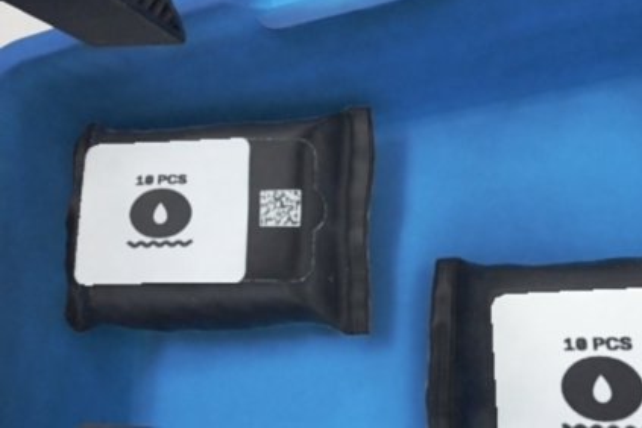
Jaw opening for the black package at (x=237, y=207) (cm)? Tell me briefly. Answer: Roughly 7.8 centimeters.
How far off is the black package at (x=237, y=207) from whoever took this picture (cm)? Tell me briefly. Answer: Somewhere near 23.8 centimeters.
